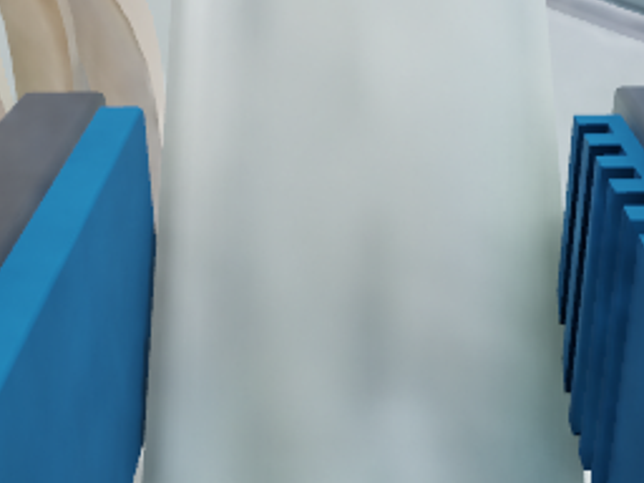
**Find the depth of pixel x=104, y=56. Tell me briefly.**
The distance from the camera to pixel x=104, y=56 is 267 mm.

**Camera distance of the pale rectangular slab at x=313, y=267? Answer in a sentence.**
From the look of it, the pale rectangular slab at x=313, y=267 is 83 mm from the camera.

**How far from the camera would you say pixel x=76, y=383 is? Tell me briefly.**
The camera's distance to pixel x=76, y=383 comes out to 60 mm.

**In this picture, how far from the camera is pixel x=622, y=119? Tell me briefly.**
Pixel x=622, y=119 has a depth from the camera of 78 mm.

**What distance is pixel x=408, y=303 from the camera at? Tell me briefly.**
Pixel x=408, y=303 sits 83 mm from the camera.

